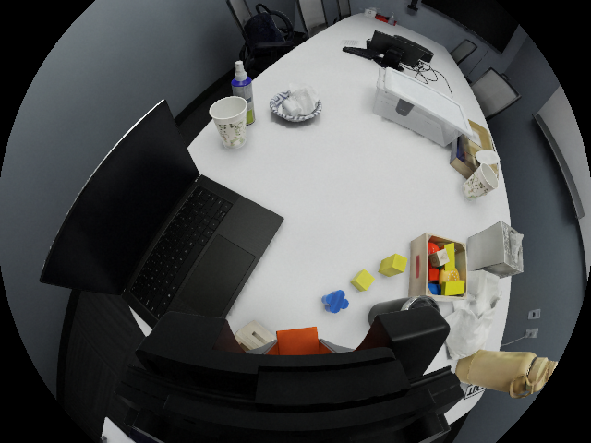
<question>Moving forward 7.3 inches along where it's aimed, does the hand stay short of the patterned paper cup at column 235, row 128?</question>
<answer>yep</answer>
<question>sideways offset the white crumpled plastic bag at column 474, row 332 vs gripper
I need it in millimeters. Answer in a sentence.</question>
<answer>The left-right offset of the white crumpled plastic bag at column 474, row 332 with respect to the end effector is 397 millimeters to the right.</answer>
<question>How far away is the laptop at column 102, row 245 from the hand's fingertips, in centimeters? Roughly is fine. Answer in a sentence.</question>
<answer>From the fingertips, the distance to the laptop at column 102, row 245 comes to 35 centimeters.</answer>
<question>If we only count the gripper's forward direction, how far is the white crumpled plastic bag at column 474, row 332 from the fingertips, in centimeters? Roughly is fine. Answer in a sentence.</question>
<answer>Along the tool axis, the white crumpled plastic bag at column 474, row 332 sits beyond the tool tip by 9 centimeters.</answer>
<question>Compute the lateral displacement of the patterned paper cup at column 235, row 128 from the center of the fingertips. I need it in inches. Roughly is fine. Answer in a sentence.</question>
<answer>The sideways correction needed to align the end effector with the patterned paper cup at column 235, row 128 is 5 inches to the left.</answer>
